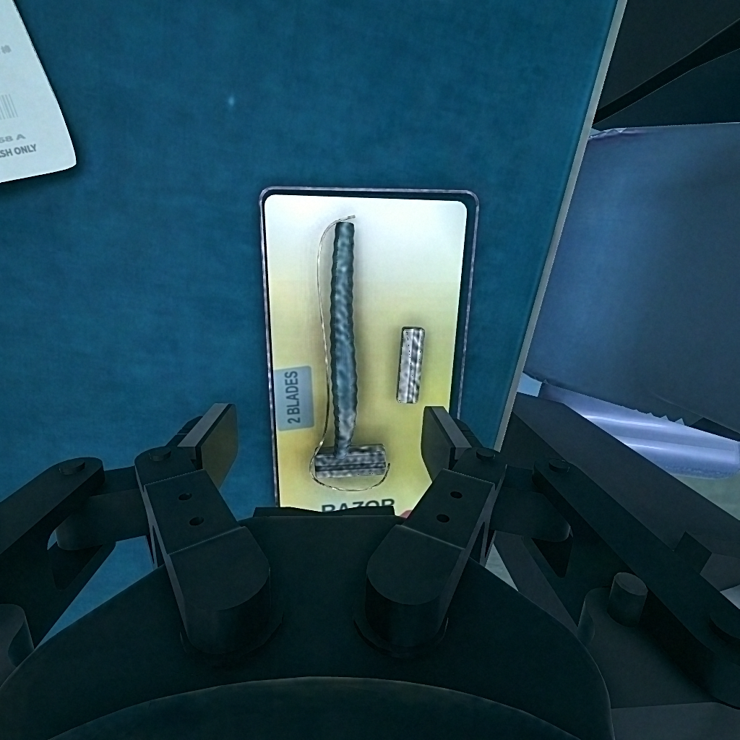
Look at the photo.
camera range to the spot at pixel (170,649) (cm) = 5
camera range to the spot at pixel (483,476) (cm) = 10
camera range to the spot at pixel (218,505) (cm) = 8
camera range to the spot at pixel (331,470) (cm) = 20
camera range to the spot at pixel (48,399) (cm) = 20
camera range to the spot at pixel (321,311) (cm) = 18
